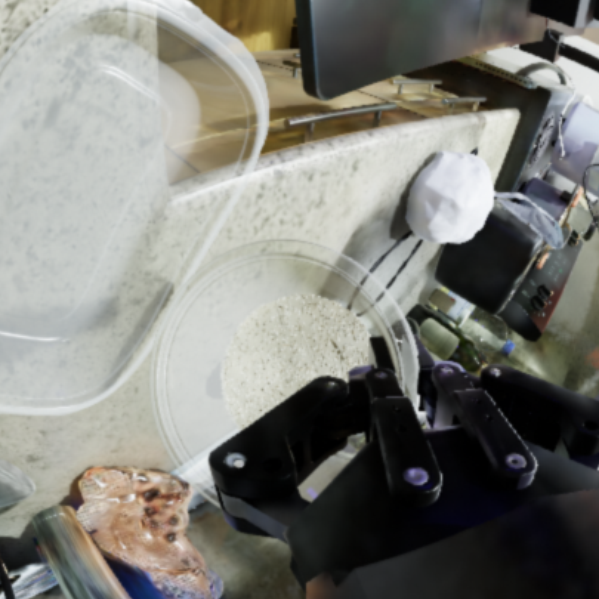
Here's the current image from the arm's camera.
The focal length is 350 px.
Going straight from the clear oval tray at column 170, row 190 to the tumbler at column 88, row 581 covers 41.9 cm.
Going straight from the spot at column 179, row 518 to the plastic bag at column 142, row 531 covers 5.9 cm.
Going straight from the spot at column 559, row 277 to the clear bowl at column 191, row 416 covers 125.6 cm.
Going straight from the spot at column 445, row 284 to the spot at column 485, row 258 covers 13.9 cm.
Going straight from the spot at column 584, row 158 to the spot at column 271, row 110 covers 91.6 cm.
